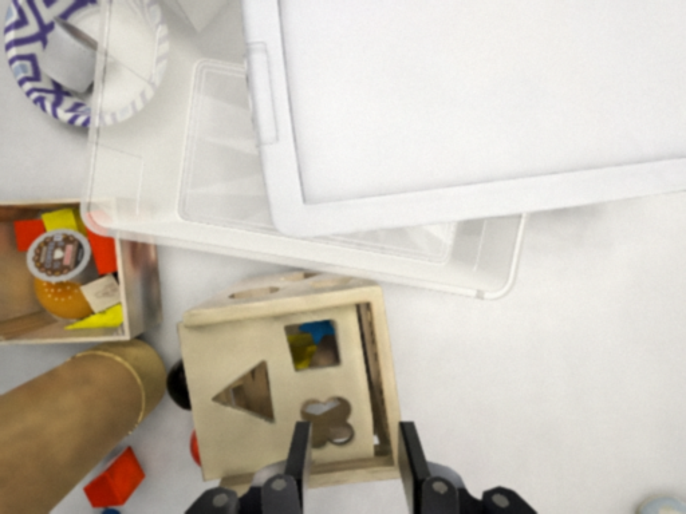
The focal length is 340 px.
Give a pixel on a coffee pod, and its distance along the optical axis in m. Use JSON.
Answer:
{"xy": [78, 267], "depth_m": 0.311}

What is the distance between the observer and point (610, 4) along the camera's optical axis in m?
0.236

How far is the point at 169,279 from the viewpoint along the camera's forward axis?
0.372 meters

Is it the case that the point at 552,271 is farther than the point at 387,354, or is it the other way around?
the point at 552,271

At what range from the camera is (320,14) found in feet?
0.759

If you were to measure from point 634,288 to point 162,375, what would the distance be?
522mm

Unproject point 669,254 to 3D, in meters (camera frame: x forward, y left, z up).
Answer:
(0.373, -0.356, 0.002)

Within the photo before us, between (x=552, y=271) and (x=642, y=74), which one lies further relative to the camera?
(x=552, y=271)

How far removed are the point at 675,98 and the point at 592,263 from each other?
0.181m

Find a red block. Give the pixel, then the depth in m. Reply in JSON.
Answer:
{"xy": [102, 487], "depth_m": 0.351}

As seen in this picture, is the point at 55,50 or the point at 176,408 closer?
the point at 55,50

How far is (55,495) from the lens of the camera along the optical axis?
23.2 cm

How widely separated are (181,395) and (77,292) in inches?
6.01

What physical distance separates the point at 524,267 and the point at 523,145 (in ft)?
0.575

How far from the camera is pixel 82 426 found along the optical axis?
25.7cm

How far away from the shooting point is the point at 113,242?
321 millimetres

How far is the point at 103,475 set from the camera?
350mm

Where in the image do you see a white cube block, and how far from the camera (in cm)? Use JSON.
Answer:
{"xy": [102, 289], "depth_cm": 33.6}

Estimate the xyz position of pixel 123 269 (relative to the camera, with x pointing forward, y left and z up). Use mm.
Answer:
(311, 199, -12)

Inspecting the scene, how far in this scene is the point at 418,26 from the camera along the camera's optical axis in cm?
23.4
